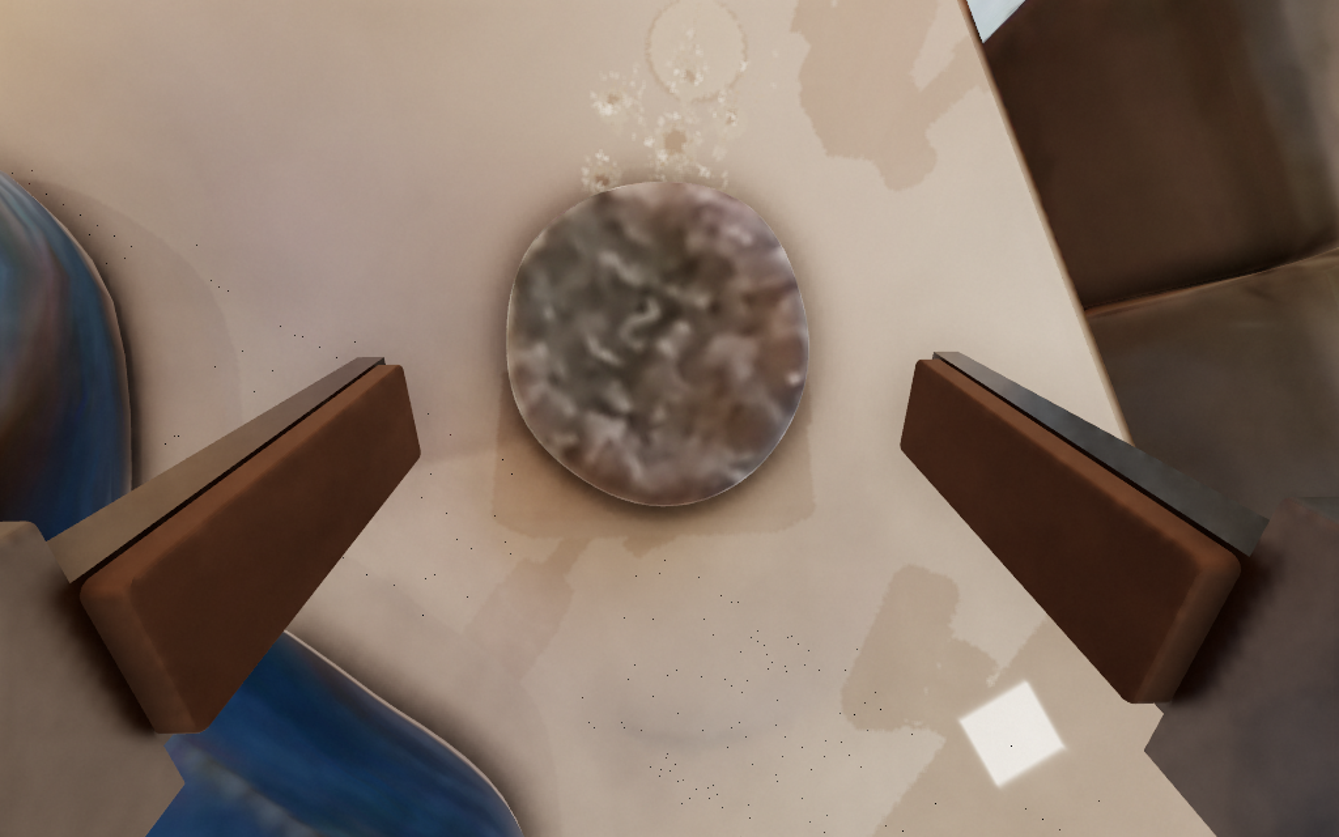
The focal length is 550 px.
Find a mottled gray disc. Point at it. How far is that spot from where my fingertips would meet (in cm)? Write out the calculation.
Where the fingertips would meet: at (663, 407), depth ~ 8.3 cm
Mottled gray disc: at (658, 272), depth ~ 11.0 cm
Ahead = object depth - fingertip depth = 11.0 - 8.3 = 2.7 cm
Right of the fingertips ~ -0.1 cm
Down from the fingertips ~ -2.8 cm
Distance = sqrt(ahead**2 + right**2 + down**2) = sqrt(2.7**2 + (-0.1)**2 + (-2.8)**2) = 3.9 cm
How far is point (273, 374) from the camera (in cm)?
11.7
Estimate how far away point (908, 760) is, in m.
0.127
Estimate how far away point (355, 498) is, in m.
0.065
